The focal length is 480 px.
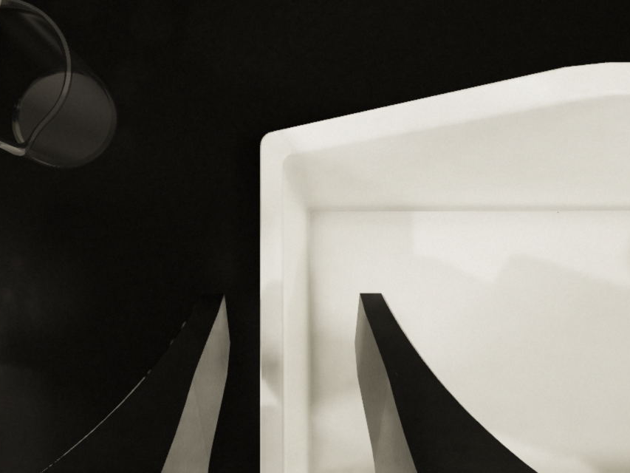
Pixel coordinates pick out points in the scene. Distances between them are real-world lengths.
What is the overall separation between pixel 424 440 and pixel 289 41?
0.622 ft

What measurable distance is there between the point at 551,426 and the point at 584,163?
12.4 centimetres

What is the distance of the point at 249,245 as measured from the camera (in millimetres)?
216

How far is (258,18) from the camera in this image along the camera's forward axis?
223mm

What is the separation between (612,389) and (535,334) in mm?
42

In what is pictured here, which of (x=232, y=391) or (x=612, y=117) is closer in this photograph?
(x=612, y=117)

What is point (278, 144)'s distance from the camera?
155mm

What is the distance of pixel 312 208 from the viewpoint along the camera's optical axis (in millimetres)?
212

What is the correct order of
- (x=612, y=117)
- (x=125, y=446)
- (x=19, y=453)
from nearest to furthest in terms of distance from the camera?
(x=125, y=446), (x=612, y=117), (x=19, y=453)

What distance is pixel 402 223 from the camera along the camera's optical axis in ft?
0.713

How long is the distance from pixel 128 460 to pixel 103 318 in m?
0.144

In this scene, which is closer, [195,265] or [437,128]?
[437,128]

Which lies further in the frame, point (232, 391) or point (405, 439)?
point (232, 391)

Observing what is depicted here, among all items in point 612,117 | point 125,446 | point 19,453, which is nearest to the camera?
point 125,446

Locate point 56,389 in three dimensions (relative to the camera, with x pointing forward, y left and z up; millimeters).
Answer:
(206, 113, -67)

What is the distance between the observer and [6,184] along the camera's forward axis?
21.1 cm

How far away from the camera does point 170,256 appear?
8.39 inches

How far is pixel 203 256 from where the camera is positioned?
0.214 metres

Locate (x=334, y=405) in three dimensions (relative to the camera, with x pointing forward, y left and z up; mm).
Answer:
(210, -9, -74)

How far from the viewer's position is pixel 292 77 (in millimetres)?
222

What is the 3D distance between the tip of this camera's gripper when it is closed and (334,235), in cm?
8.2

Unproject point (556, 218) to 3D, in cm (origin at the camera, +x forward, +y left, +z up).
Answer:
(22.2, -10.9, 0.8)

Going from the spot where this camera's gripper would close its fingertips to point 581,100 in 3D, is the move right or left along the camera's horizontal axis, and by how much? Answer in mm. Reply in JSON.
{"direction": "right", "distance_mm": 66}

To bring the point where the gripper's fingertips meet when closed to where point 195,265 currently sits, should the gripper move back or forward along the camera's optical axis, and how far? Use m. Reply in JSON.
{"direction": "forward", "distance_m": 0.075}

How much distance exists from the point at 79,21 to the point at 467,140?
18.7 centimetres

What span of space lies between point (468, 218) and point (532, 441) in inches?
4.00

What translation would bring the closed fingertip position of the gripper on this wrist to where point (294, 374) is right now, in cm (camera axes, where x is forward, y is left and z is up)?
(3.7, 0.1, -2.6)
